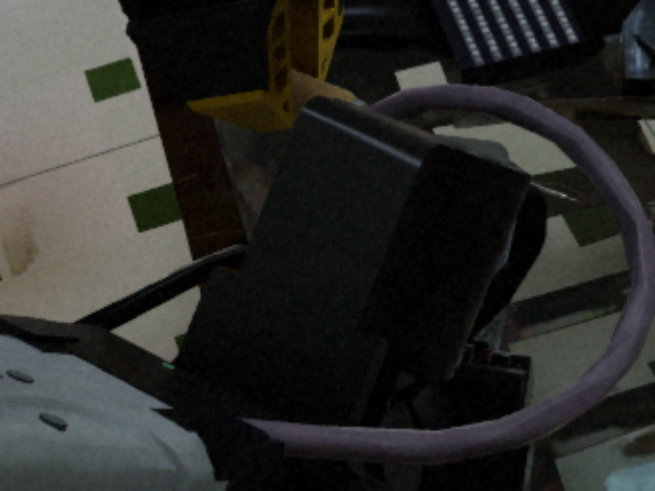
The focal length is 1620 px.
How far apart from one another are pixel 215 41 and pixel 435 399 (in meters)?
0.181

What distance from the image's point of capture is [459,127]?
0.711 meters

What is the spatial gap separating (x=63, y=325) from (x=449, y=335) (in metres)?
0.103

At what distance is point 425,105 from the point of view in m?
0.469

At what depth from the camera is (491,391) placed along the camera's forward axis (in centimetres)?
51.1

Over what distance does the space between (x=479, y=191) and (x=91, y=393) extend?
13.1 cm

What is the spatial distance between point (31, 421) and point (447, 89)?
210 millimetres

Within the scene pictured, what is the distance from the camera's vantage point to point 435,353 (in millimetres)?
416

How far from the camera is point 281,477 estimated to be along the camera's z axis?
0.348m

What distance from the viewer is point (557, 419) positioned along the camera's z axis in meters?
0.379

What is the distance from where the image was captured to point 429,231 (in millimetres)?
404

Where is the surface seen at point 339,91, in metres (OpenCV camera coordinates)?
(0.005, -0.061, 0.646)

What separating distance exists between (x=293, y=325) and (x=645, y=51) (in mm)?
355

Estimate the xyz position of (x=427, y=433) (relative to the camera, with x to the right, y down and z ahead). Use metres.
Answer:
(0.022, 0.042, 0.360)

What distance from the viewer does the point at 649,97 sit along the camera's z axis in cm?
70.2

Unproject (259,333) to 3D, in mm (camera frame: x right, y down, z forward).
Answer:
(-17, 22, 400)

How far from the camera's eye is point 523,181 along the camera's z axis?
418 millimetres
